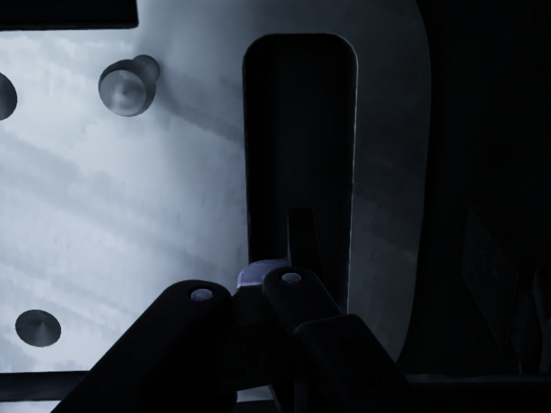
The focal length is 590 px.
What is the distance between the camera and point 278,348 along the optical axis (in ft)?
0.40

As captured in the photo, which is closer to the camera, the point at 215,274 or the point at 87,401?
the point at 87,401

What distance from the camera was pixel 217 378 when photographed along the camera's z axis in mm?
118

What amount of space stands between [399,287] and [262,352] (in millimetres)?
67

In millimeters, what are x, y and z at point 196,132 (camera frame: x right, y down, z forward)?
(-20, -19, 154)

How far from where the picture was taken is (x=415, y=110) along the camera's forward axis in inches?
6.03

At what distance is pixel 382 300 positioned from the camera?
17.5 cm

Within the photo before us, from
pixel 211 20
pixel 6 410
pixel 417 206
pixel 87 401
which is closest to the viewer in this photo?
pixel 87 401

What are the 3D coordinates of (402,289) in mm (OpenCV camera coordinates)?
(37, 24, 174)

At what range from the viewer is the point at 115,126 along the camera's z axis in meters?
0.15

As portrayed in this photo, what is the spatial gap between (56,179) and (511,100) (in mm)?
131

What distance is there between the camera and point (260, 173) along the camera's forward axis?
0.593 feet

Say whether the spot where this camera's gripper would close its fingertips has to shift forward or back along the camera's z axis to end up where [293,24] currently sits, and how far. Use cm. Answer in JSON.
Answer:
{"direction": "back", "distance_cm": 2.6}

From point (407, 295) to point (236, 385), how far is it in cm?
7.3

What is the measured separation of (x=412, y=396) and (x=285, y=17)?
9.5 cm

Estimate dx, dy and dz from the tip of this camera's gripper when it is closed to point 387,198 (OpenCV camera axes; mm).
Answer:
(-1, -10, -7)

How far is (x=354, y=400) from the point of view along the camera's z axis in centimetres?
8.3

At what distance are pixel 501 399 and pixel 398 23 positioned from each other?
0.09 m

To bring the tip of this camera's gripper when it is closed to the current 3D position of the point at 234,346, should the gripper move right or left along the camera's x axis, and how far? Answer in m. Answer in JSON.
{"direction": "left", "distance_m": 0.040}

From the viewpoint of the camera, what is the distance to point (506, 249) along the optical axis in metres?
0.14

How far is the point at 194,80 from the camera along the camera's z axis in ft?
0.49

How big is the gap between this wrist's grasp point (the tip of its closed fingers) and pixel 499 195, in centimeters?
4.3

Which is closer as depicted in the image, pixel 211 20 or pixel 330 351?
pixel 330 351

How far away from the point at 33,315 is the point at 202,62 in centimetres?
9.1

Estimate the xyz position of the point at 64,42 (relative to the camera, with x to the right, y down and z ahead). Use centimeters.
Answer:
(-5.1, -4.0, 14.4)

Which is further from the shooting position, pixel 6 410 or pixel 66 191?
pixel 6 410

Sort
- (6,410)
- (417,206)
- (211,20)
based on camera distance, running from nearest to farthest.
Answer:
(211,20) → (417,206) → (6,410)
